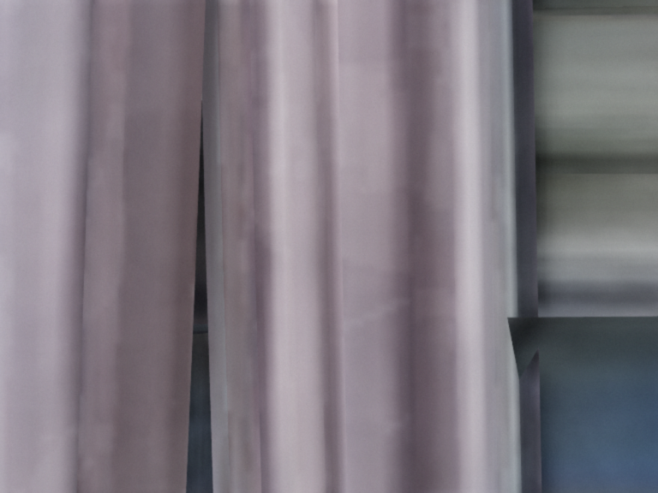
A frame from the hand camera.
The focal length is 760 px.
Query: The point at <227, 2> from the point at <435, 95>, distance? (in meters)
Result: 0.025
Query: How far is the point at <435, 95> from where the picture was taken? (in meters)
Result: 0.082
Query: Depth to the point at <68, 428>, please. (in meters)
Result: 0.084
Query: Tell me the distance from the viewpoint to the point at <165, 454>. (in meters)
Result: 0.083
